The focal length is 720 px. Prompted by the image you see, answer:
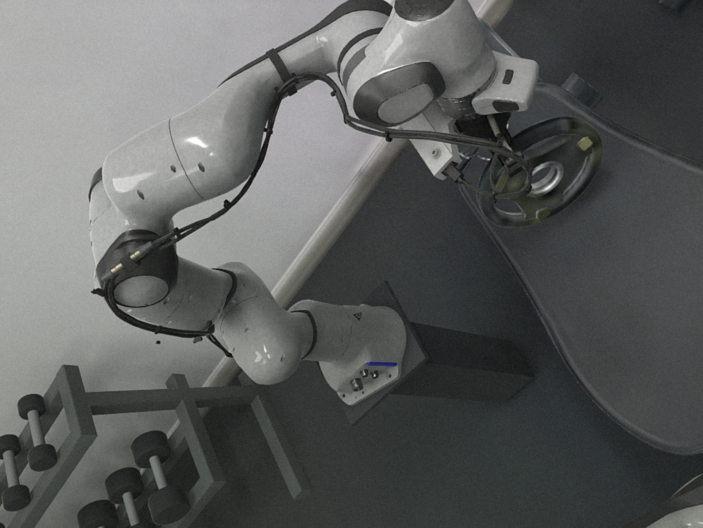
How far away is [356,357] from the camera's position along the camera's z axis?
4.500ft

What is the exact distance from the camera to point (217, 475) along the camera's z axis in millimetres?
2089

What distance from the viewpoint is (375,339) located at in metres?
1.385

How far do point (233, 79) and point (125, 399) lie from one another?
4.732 ft

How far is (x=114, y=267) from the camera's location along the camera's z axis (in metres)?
0.854

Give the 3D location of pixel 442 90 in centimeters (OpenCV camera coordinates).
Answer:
(10.9, -20.7, 85.9)

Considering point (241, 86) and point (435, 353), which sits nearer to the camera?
point (241, 86)

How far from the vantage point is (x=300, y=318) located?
123.4 cm

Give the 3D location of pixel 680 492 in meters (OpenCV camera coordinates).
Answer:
(0.313, 0.217, 0.686)

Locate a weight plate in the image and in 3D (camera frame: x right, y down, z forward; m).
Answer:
(553, 193), at (0.324, -0.113, 1.156)

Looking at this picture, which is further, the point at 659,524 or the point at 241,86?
the point at 241,86

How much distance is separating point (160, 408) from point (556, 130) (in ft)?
5.225

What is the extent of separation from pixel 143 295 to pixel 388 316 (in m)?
0.622

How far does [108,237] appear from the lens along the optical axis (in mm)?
908

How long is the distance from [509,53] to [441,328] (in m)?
0.622

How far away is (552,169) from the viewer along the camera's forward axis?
1.135 m

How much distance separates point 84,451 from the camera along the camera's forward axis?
1.960 meters

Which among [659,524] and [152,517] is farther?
[152,517]
